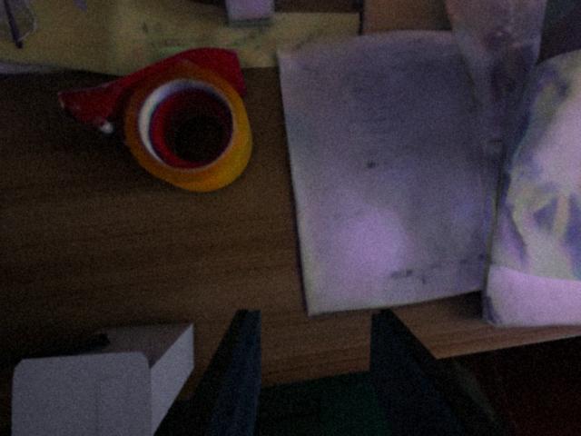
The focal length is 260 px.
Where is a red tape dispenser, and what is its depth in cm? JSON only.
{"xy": [177, 96], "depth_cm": 26.5}
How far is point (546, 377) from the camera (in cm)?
89.9
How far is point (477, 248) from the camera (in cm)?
30.3
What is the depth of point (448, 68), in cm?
30.7
